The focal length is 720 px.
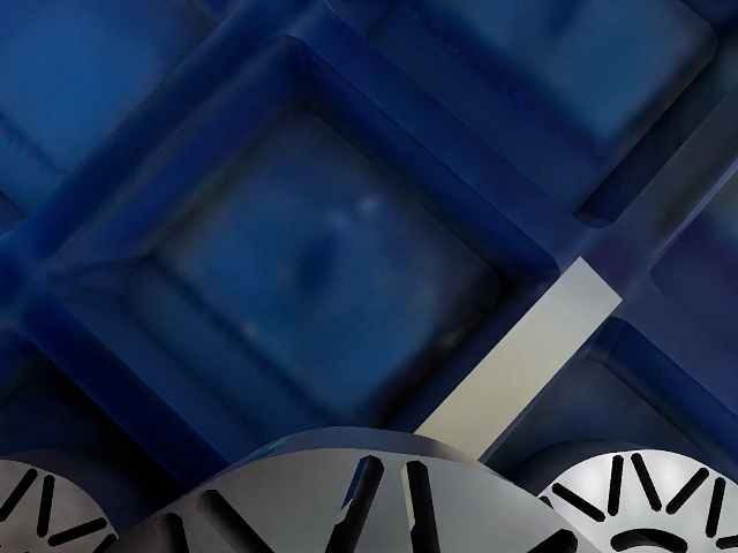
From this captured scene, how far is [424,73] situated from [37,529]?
177 mm

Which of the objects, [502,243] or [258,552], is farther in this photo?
[502,243]

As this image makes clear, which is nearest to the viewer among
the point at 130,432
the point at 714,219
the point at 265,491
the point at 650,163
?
the point at 265,491

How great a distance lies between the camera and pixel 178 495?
0.221 metres

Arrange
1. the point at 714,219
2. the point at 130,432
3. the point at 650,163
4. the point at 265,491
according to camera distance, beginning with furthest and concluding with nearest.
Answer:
the point at 714,219 → the point at 650,163 → the point at 130,432 → the point at 265,491

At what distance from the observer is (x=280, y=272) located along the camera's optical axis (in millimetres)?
231

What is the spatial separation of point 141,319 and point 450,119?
11.4 cm

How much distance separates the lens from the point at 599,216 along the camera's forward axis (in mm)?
214

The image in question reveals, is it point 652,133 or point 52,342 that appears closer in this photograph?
point 52,342

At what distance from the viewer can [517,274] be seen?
0.220 m

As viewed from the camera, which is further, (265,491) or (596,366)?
(596,366)

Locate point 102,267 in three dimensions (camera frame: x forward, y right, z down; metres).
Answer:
(0.217, -0.080, -0.003)

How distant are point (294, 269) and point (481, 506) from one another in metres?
0.162

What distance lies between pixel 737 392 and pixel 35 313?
0.191 m

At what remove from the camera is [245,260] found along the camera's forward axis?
23.2 cm

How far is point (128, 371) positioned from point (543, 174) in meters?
0.142

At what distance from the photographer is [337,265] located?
0.759 feet

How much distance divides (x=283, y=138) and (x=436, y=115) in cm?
5.7

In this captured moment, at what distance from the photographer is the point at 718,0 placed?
0.772 ft

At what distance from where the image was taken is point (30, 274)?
0.199 metres

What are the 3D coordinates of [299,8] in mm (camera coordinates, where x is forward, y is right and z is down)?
(210, -20, -78)

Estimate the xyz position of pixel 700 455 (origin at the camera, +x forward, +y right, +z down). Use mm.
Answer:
(223, 102, 55)

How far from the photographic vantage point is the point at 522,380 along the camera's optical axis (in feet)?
0.636
